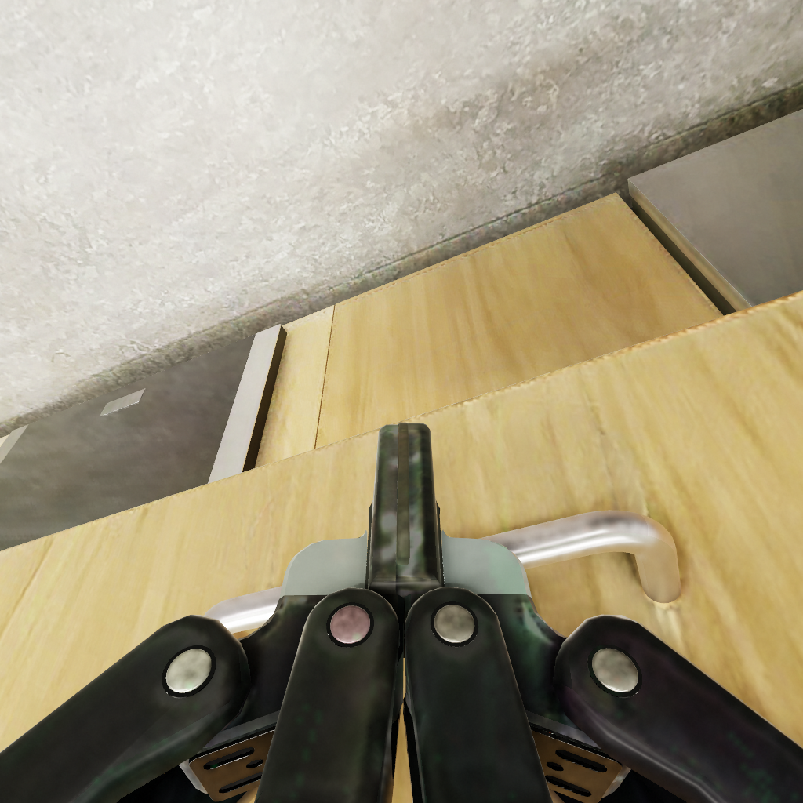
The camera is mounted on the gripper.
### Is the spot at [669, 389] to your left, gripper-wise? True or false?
False

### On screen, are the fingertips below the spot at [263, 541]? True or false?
False

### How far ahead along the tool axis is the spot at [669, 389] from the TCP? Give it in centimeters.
3.7

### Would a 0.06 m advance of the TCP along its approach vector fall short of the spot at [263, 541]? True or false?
False

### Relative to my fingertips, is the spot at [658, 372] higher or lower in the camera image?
Higher

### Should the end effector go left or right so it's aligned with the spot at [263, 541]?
left

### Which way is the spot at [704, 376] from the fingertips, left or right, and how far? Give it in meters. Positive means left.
-0.085

